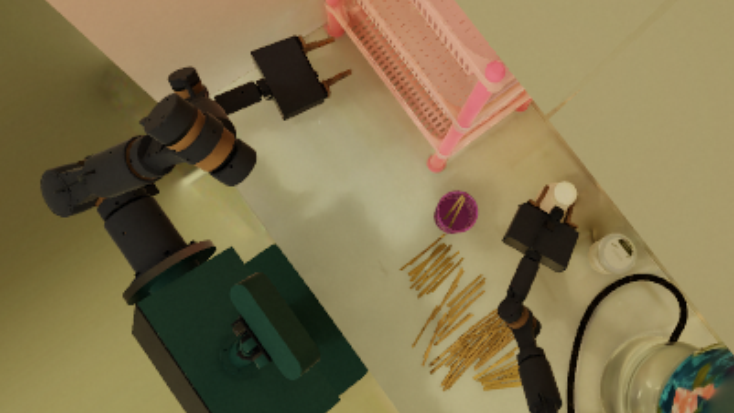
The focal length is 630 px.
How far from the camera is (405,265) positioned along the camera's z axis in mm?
1426

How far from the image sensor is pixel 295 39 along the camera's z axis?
1.224 metres

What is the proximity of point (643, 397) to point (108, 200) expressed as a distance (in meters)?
1.058

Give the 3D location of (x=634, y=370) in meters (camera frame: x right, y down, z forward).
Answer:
(0.545, 0.335, 1.252)

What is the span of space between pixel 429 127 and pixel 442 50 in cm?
26.5

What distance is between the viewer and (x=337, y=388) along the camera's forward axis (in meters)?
1.980

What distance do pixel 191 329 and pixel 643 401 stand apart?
0.855 metres

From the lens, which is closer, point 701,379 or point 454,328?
point 701,379

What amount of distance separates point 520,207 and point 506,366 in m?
0.364

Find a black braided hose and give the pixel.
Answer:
[656, 278]

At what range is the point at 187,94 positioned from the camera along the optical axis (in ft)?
3.772

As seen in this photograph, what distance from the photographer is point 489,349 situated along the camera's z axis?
1399 mm

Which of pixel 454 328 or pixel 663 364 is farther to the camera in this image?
pixel 454 328

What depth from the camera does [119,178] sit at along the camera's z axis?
0.971m

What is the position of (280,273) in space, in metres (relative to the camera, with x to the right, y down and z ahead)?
(-0.264, 0.205, 2.024)

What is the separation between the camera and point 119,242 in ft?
3.696

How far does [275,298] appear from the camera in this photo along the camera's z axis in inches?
35.91

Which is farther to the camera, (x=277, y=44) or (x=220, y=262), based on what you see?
(x=277, y=44)
